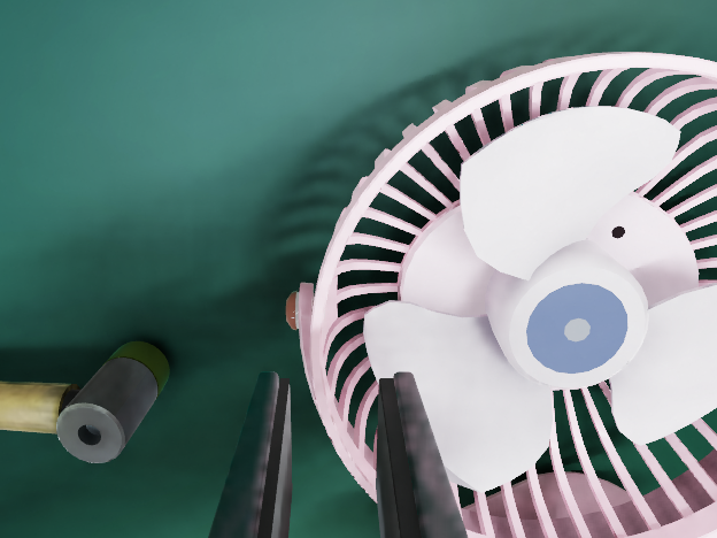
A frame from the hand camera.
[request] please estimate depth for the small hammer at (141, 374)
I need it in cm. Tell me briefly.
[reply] Around 23.1 centimeters.
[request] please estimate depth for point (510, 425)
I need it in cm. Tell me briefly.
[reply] Around 20.8 centimeters.
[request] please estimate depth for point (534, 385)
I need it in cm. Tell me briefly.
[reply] Around 20.3 centimeters.
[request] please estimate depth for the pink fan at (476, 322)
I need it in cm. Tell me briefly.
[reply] Around 21.2 centimeters.
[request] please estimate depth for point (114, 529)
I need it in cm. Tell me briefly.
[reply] Around 28.5 centimeters.
